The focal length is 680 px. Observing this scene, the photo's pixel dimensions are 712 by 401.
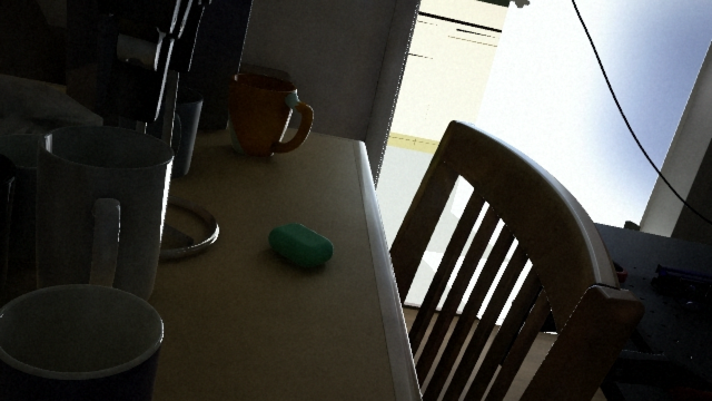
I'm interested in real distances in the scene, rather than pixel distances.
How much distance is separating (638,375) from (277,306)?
0.939 feet

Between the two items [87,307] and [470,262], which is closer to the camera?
[87,307]

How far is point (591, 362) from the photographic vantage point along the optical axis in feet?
1.605

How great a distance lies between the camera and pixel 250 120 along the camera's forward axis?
85.7 centimetres

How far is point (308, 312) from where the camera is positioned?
0.563 meters

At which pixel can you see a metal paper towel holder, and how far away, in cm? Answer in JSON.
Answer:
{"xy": [185, 251], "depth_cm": 60.0}

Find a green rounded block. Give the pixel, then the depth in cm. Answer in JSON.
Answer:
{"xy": [288, 242], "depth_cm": 63.3}

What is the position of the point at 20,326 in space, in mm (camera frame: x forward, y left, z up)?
(343, 168, -63)

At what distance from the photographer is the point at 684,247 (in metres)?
0.895

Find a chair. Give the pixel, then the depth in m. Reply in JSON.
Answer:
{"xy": [514, 198], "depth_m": 0.724}

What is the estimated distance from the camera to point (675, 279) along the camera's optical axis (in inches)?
27.48

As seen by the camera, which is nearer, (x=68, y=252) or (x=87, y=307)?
(x=87, y=307)

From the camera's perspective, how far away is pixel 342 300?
1.946 feet

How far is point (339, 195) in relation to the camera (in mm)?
825

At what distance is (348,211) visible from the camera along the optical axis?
2.576ft

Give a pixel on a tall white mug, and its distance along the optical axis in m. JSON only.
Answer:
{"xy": [85, 186], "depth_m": 0.439}

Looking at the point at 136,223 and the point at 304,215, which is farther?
the point at 304,215

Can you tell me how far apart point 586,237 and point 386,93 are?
4.183 ft

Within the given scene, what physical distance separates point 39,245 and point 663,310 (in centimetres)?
56.4

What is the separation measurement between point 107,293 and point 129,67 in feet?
0.450

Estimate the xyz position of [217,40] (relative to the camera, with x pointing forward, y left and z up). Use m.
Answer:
(0.895, 0.181, 0.209)
